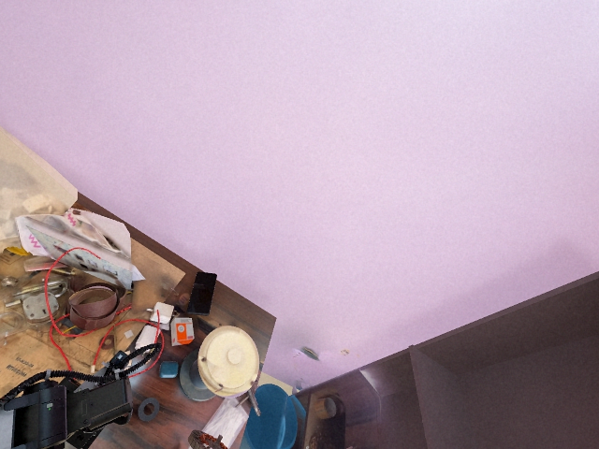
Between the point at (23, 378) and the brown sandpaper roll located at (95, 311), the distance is 7 inches.
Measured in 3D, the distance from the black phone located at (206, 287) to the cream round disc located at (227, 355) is 13 inches.
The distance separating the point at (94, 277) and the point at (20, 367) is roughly 11 inches.
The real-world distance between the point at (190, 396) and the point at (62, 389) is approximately 18 inches.
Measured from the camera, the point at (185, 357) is 30 inches away.
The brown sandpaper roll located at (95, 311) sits 24 inches from the camera.
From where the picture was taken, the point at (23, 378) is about 21 inches away.
